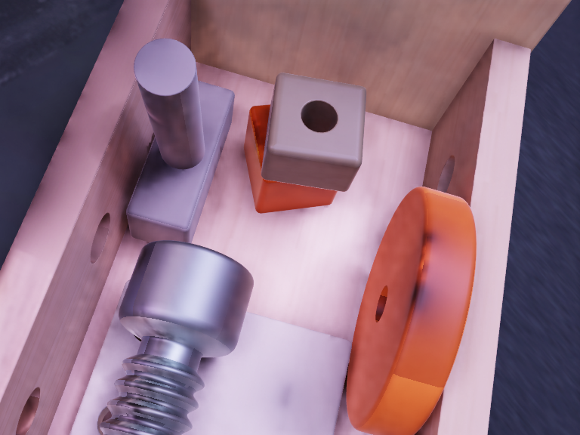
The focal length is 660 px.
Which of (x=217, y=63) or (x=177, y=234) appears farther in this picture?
(x=217, y=63)

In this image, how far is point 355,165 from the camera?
0.650 feet

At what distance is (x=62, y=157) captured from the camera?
173mm

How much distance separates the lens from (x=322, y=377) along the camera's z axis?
209 mm

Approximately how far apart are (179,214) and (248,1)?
0.247 ft

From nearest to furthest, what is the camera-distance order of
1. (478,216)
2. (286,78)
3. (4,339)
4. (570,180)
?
(4,339), (478,216), (286,78), (570,180)

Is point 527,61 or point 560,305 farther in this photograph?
point 560,305

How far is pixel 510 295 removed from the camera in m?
0.255

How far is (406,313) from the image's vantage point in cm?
16.1

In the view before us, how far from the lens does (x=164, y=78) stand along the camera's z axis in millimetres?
156

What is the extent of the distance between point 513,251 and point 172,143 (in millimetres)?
146

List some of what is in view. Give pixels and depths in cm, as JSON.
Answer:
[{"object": "silver-grey toy", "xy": [168, 279], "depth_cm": 17.9}, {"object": "light grey-beige cube nut", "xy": [329, 131], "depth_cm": 20.0}, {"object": "orange wheel", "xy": [381, 379], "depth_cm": 16.7}]

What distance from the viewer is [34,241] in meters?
0.163

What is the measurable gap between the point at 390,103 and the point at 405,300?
0.110 m

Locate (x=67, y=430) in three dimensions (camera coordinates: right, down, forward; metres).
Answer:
(-0.068, 0.065, 0.202)

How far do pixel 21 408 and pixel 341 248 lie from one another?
118mm

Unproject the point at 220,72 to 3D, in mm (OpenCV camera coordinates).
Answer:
(-27, -57, 260)

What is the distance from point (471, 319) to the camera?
17.1 cm
